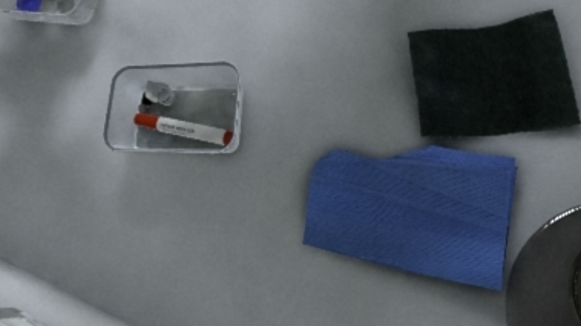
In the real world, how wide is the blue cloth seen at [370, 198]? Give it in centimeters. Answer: 12.4
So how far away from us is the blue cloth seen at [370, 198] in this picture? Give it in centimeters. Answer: 59.0
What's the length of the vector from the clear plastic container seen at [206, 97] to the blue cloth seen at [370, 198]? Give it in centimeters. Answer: 23.3
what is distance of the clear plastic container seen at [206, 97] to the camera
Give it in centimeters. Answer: 70.2
